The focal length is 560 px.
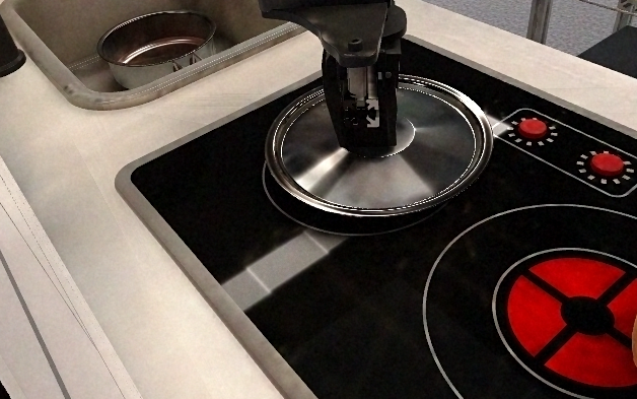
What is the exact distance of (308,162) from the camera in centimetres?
24.2

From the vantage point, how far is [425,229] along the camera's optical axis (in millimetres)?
223

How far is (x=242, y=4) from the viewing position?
1.533 feet

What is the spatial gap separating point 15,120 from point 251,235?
7.29 inches

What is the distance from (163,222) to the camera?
0.791ft

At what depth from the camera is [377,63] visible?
0.649ft

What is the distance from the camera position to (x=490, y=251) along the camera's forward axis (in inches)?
8.32

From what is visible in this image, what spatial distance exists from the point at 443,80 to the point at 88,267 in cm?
19.8

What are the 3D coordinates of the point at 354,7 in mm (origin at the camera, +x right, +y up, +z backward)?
(12, 65, -192)

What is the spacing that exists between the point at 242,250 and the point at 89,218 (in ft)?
0.263

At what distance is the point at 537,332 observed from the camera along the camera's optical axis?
18.4cm

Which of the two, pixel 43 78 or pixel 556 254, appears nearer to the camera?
pixel 556 254

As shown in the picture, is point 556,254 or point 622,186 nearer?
point 556,254

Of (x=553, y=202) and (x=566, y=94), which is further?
(x=566, y=94)

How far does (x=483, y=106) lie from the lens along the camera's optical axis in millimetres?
281

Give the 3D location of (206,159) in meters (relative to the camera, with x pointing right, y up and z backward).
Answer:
(-0.054, 0.019, -0.271)

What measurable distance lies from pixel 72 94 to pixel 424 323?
0.819ft
